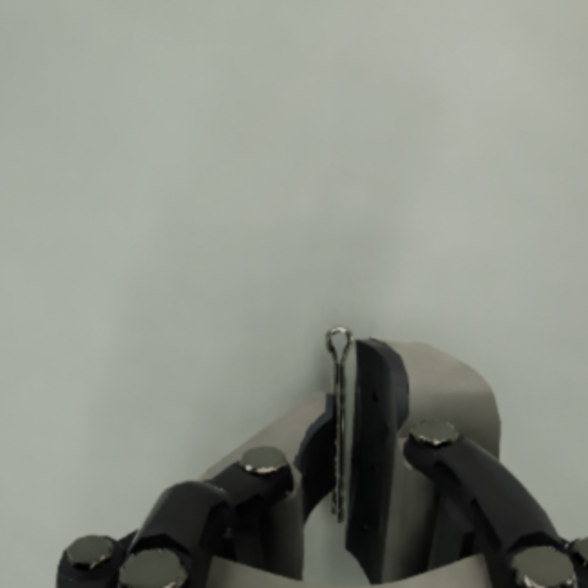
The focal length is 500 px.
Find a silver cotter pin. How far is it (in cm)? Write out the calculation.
Position in the image: (331, 331)
Opposite edges: (339, 326), (339, 522)
Apparent size = 522 - 326 = 196 px
Actual size ≈ 5.4 cm
Distance from the camera = focal length * actual size / apparent size = 500 * 5.4 / 196 = 13.8 cm
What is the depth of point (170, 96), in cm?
14.3
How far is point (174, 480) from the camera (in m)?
0.143
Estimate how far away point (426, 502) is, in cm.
7.7
